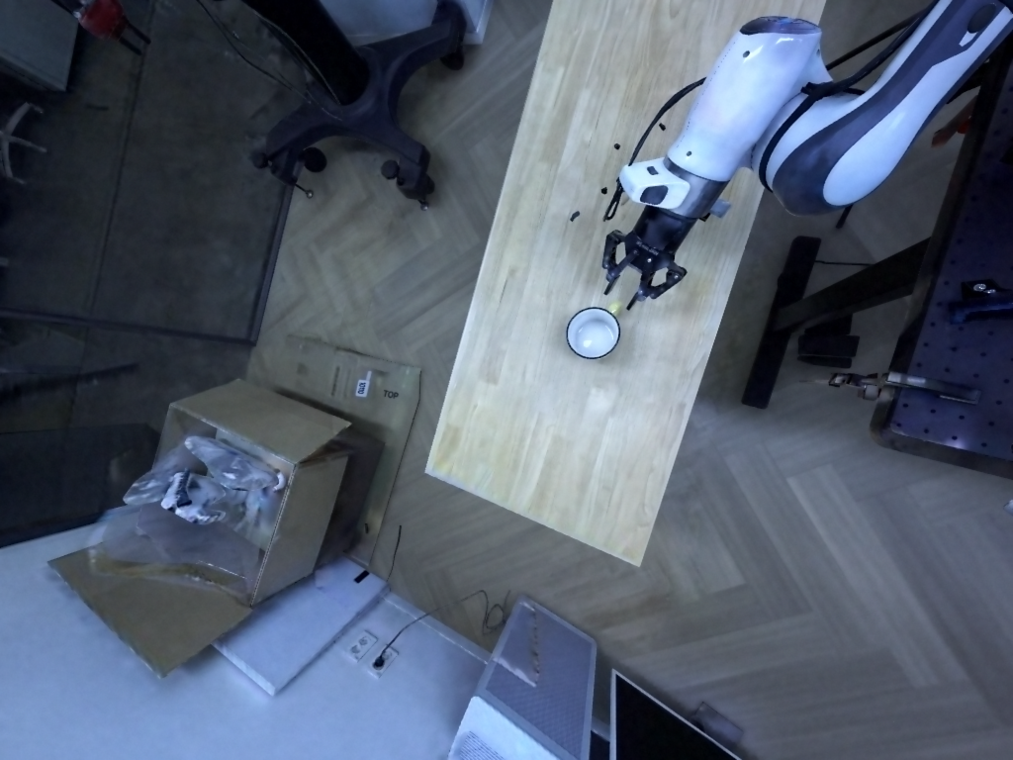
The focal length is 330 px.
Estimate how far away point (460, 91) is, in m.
1.574
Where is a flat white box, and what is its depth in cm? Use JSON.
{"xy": [318, 598], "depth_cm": 144.3}
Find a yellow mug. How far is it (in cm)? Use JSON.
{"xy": [582, 332], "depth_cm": 68.4}
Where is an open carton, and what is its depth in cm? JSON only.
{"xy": [174, 565], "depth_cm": 133.0}
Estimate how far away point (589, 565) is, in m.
1.346
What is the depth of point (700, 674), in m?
1.215
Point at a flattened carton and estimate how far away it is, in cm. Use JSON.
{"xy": [335, 372], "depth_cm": 176.0}
